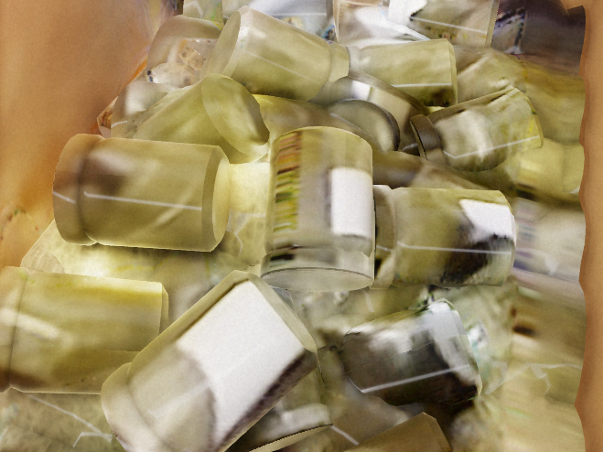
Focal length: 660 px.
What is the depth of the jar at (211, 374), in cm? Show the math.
Physical size ≈ 12.9 cm
Edge pixels: (125, 449), (290, 308)
Apparent size = √((290 − 125)² + (449 − 308)²) = 217 px
Depth = focal length × physical size / apparent size = 660 × 12.9 / 217 = 39.2 cm
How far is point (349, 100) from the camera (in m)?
0.637
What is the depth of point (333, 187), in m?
0.486
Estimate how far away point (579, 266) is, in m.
0.578
